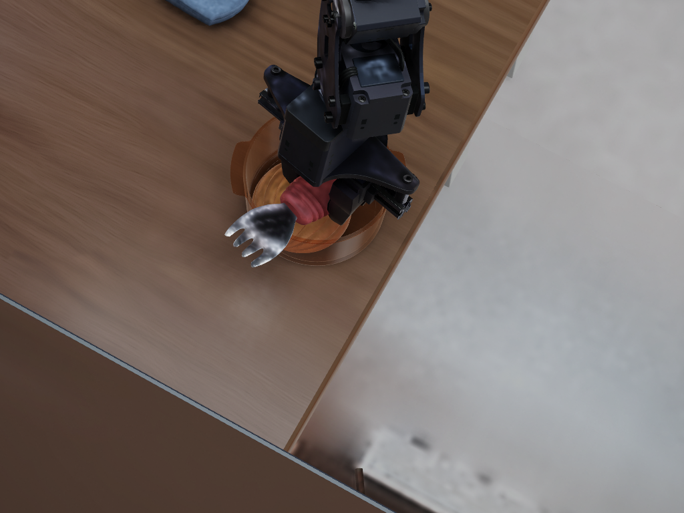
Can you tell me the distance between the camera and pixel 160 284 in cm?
92.1

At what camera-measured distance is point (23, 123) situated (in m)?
0.95

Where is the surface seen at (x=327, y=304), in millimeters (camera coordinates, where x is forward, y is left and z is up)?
(923, 8, -27)

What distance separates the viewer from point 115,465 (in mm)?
771

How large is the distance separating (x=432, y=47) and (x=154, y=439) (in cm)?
33.1

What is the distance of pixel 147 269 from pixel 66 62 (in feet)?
0.46

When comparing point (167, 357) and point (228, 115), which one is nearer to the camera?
point (167, 357)

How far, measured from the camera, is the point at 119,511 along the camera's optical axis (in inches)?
30.03

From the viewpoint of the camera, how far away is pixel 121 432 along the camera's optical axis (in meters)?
0.78

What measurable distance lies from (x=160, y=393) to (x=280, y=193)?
175 millimetres

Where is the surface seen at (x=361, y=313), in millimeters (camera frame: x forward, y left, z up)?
(922, -11, -32)

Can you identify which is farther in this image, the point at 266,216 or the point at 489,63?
the point at 489,63

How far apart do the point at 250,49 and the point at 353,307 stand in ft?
0.57

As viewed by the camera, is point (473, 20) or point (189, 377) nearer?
point (189, 377)

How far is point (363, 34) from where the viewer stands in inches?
29.78

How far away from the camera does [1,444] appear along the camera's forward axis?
77.2cm

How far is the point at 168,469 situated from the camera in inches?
30.39

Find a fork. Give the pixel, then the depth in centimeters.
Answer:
(273,231), 88.5 centimeters
